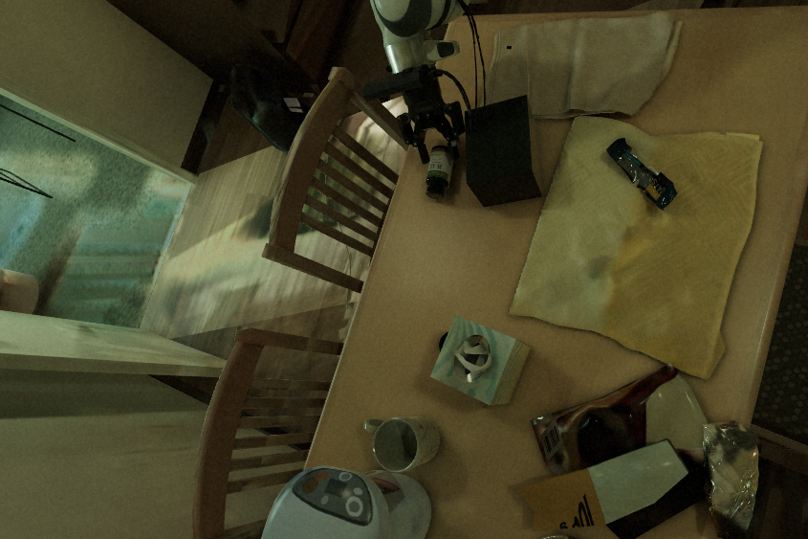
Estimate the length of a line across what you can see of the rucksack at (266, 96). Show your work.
Real size ≈ 23.9 cm
Edges: (246, 121), (279, 82)
Size in the image = sqrt((279 - 246)^2 + (121 - 82)^2) = 51 px
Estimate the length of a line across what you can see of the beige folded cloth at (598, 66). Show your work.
Real size ≈ 36.2 cm
Edges: (486, 77), (672, 60)
Size in the image = sqrt((672 - 486)^2 + (77 - 60)^2) = 187 px
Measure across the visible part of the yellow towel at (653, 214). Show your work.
Real size ≈ 38.3 cm
Edges: (613, 339), (680, 134)
Size in the image = sqrt((680 - 613)^2 + (339 - 134)^2) = 216 px
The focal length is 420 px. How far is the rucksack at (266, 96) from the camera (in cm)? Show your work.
Depth = focal length * real size / size in the image = 420 * 23.9 / 51 = 196.8 cm
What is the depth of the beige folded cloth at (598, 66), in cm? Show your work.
Depth = focal length * real size / size in the image = 420 * 36.2 / 187 = 81.3 cm
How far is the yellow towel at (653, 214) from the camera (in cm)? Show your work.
Depth = focal length * real size / size in the image = 420 * 38.3 / 216 = 74.5 cm
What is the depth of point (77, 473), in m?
1.084
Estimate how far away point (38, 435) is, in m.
1.213
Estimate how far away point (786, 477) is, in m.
1.225
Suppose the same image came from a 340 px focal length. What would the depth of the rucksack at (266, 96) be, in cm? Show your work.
Depth = focal length * real size / size in the image = 340 * 23.9 / 51 = 159.3 cm
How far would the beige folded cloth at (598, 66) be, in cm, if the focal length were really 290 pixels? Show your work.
Depth = focal length * real size / size in the image = 290 * 36.2 / 187 = 56.1 cm
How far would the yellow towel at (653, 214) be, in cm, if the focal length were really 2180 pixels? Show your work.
Depth = focal length * real size / size in the image = 2180 * 38.3 / 216 = 386.5 cm
